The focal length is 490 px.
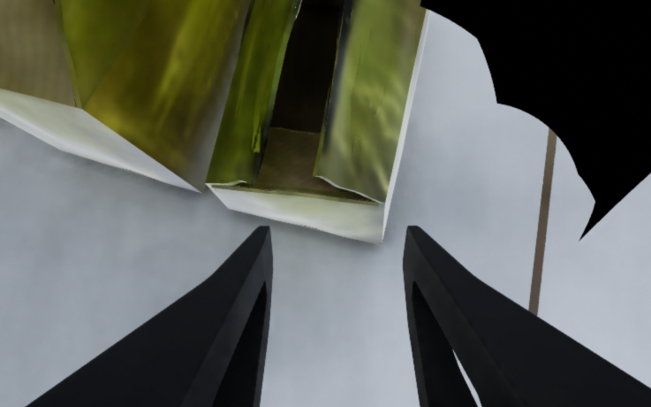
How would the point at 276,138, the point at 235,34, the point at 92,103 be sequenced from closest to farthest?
the point at 92,103, the point at 276,138, the point at 235,34

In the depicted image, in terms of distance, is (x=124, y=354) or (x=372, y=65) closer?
(x=124, y=354)

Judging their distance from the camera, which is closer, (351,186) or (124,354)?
(124,354)

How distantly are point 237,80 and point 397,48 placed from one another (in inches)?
2.84

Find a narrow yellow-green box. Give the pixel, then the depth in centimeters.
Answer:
(337, 129), 18.6 centimeters

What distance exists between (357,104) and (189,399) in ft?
0.499

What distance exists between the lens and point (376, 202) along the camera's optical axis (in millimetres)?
209

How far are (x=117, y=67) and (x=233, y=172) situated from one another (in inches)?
2.34

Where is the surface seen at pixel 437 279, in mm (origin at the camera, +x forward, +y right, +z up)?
(95, 22, -15)

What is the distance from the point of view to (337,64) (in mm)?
186

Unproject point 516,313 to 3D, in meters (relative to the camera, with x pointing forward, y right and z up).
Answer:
(0.080, 0.031, -0.018)

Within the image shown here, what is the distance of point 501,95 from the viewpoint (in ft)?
0.055

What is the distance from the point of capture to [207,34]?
0.793 feet

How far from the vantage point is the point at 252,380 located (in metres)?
0.109

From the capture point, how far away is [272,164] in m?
0.219

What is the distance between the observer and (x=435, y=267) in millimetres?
98

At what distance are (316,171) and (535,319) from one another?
0.367ft

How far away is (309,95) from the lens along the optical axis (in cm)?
31.0
